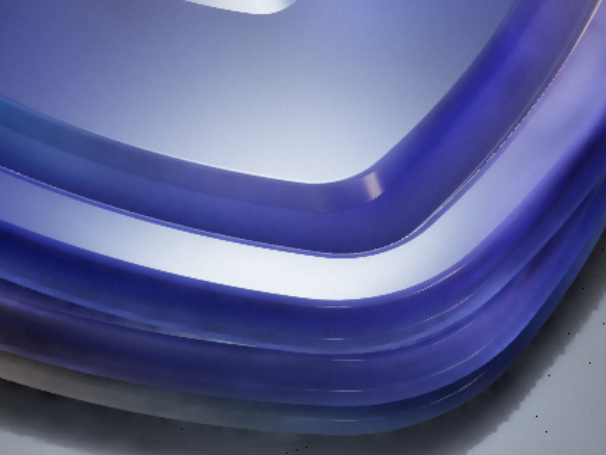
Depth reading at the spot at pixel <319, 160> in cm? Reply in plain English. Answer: The spot at pixel <319, 160> is at a depth of 32.1 centimetres.
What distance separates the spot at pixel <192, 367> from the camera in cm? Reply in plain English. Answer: In this image, the depth of the spot at pixel <192, 367> is roughly 31.4 centimetres.
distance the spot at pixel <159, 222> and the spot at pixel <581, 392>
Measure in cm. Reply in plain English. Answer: As the crow flies, the spot at pixel <159, 222> to the spot at pixel <581, 392> is 7.7 centimetres.
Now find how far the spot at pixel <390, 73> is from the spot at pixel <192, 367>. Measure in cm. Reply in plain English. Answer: The vector from the spot at pixel <192, 367> to the spot at pixel <390, 73> has a length of 5.9 centimetres.
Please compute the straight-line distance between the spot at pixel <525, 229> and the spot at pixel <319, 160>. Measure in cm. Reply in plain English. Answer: A string stretched from the spot at pixel <525, 229> to the spot at pixel <319, 160> would measure 3.5 centimetres.
